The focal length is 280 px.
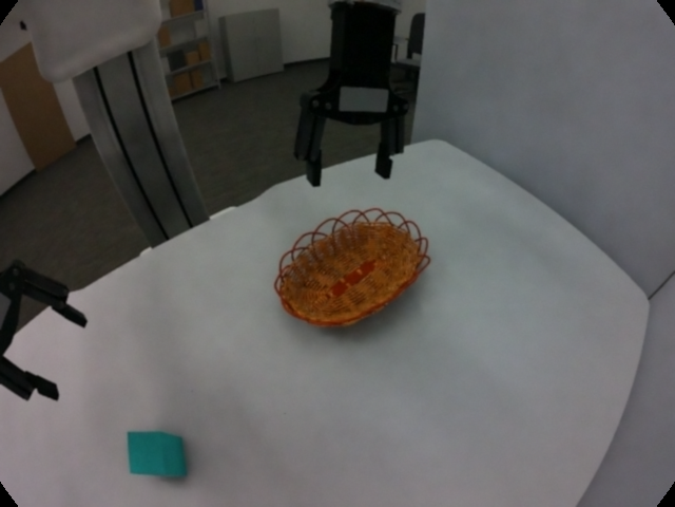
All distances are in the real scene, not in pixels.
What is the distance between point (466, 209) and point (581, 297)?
23.1 cm

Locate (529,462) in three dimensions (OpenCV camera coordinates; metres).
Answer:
(0.187, 0.202, 0.173)

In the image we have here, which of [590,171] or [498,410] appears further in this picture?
[590,171]

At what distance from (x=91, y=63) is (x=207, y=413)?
0.486 metres

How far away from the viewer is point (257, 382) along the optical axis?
0.244 metres

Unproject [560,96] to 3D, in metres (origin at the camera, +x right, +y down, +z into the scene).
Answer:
(0.394, -0.277, 0.330)

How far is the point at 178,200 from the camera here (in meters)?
0.626

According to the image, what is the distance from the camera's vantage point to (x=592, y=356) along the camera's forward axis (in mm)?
235

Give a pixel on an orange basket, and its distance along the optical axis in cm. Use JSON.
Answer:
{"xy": [403, 279], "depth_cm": 29.9}

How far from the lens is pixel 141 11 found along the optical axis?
214 millimetres

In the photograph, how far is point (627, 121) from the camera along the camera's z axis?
0.797ft

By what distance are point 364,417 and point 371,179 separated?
0.367 m

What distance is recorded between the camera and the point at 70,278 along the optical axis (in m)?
1.218

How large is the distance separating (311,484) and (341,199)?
0.373m

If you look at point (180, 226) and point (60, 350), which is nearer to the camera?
point (60, 350)

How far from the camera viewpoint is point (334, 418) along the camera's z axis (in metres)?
0.222

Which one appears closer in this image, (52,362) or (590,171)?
(52,362)

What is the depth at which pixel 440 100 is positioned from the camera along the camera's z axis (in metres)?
0.558

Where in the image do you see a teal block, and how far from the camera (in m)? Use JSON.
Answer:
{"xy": [166, 458], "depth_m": 0.157}
